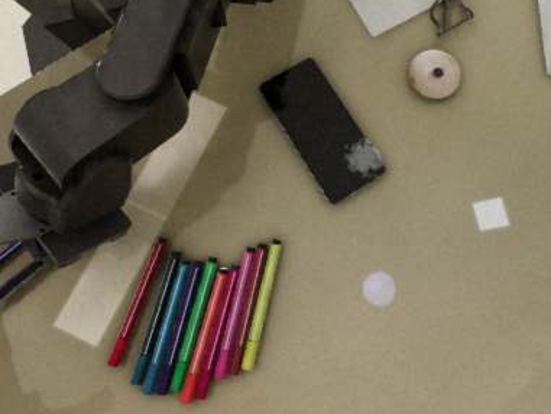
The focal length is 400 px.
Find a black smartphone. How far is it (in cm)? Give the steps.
Pixel: (292, 97)
Opposite edges: (285, 71), (359, 189)
Span in pixels = sqrt((359 - 285)^2 + (189 - 71)^2) = 139 px
True span: about 16.1 cm
Distance from the camera = focal length * true span / span in pixels = 400 * 16.1 / 139 = 46.3 cm
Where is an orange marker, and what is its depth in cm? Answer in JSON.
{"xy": [217, 285], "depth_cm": 41.2}
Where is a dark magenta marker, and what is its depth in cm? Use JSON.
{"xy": [221, 322], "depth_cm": 40.5}
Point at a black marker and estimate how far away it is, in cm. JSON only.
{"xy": [33, 265], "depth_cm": 39.7}
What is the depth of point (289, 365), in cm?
40.9
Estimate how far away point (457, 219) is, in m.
0.450
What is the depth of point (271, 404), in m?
0.401
